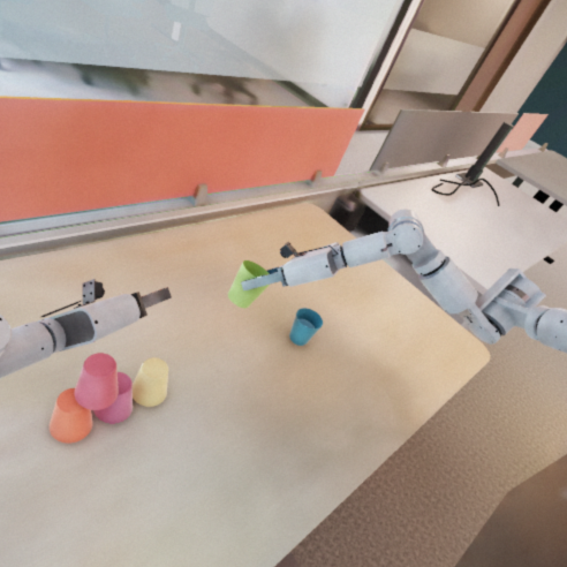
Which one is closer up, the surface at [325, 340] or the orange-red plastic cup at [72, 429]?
the orange-red plastic cup at [72, 429]

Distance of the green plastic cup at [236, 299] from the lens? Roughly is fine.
36 inches

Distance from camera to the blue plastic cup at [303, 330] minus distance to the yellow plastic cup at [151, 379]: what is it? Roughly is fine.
11 inches

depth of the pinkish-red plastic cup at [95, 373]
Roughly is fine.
28 inches

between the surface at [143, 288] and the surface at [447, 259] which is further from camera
the surface at [143, 288]

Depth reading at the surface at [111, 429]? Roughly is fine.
32 inches

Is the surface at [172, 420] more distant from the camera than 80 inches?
no

